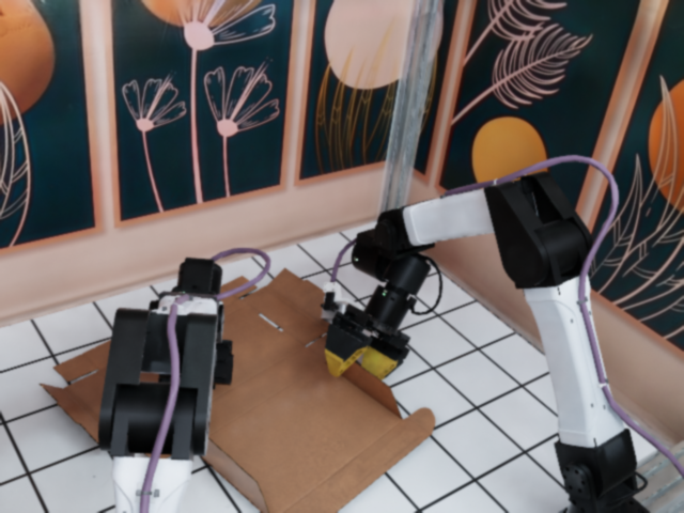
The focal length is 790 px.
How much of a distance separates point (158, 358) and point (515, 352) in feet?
2.45

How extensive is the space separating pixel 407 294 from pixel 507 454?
10.49 inches

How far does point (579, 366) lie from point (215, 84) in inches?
28.48

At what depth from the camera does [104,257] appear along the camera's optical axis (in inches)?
51.73

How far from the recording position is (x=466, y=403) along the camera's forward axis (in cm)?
119.4

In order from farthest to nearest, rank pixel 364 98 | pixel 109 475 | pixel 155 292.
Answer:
pixel 364 98, pixel 155 292, pixel 109 475

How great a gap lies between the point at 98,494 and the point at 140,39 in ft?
2.10

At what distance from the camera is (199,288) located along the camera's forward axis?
3.238ft

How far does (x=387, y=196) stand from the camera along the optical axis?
1638 mm

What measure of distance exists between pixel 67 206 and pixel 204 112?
263mm

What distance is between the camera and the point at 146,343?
2.368 ft

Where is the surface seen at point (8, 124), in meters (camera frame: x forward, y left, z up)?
(1.104, 0.468, 0.185)

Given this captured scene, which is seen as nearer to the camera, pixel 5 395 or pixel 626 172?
pixel 5 395

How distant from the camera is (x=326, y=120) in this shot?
1.45m

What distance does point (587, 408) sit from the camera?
0.91 meters

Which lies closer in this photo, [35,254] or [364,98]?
[35,254]

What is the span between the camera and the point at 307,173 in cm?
148.9

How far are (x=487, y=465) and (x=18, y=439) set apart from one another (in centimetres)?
63.3

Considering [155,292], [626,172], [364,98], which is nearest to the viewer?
[626,172]

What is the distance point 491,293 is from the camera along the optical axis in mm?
1502

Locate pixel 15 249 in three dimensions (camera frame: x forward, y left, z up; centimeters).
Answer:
(121.1, 50.2, 1.1)

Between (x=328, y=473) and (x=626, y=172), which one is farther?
(x=626, y=172)

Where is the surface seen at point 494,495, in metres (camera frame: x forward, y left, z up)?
(1.052, -0.204, -0.319)
